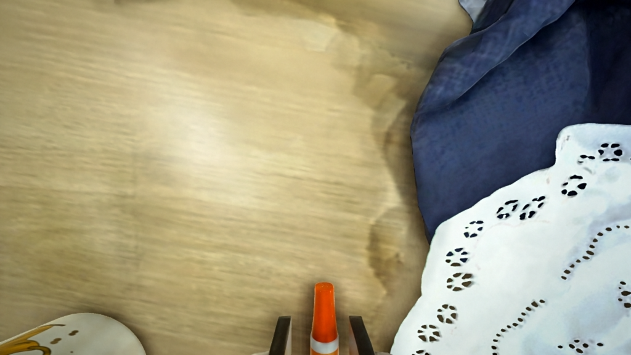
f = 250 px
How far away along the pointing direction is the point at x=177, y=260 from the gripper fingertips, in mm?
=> 6
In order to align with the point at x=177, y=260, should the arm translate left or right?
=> left
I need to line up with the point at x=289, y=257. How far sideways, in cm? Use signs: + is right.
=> -1.8
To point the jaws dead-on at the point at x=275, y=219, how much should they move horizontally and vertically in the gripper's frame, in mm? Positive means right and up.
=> (-27, 63)
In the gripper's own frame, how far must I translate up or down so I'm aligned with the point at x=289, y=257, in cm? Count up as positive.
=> 4.0
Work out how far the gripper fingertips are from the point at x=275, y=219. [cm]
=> 6.9
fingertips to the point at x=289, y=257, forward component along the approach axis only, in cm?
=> 0.6
